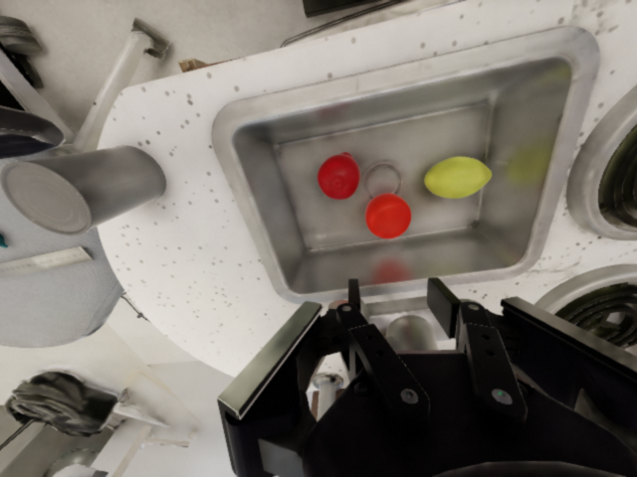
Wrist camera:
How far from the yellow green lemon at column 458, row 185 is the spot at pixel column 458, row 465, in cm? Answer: Approximately 20.0 cm
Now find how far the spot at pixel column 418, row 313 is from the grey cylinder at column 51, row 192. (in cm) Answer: Approximately 27.4 cm
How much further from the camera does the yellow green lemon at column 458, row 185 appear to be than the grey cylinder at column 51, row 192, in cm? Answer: Approximately 5.4 cm
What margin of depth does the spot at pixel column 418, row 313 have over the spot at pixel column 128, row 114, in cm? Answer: Approximately 4.1 cm
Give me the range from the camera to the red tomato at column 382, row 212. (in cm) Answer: Approximately 21.1 cm
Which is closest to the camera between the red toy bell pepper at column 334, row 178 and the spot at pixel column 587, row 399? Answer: The spot at pixel column 587, row 399
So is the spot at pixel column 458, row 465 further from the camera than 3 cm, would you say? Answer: Yes
